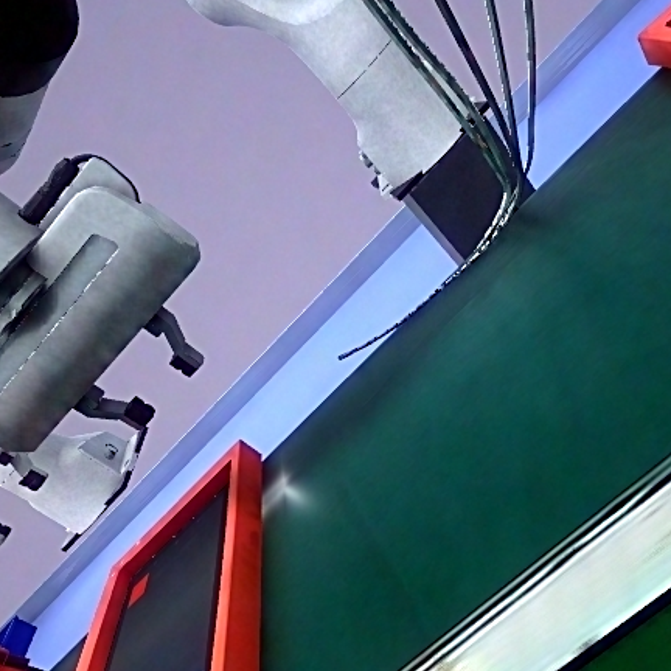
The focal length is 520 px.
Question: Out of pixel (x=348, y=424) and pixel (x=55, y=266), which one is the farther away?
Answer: pixel (x=348, y=424)

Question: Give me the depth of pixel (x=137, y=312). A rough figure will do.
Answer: about 0.37 m

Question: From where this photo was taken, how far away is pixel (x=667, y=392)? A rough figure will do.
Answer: about 0.22 m

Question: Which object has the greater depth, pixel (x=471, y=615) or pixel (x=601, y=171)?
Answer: pixel (x=601, y=171)

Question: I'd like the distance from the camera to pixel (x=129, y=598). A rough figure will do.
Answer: about 0.49 m

